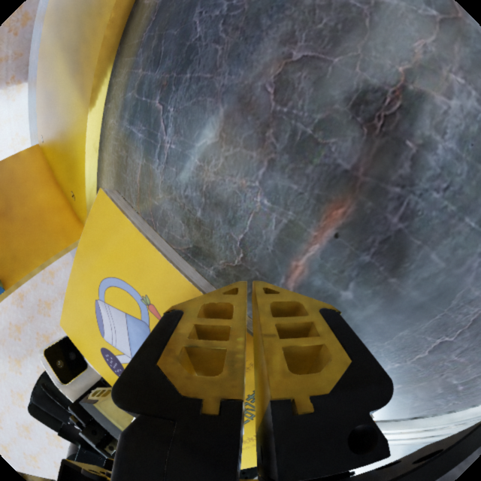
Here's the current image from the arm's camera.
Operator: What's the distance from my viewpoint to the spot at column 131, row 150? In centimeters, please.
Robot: Around 11.8 cm.
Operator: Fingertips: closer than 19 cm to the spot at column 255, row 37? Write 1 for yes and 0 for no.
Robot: 1
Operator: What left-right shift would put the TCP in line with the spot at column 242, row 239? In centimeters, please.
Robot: 0.4 cm to the left.
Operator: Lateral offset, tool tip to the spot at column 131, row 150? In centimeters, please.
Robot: 7.3 cm to the left.
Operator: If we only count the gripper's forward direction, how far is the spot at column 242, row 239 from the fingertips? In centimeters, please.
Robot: Around 2.0 cm.
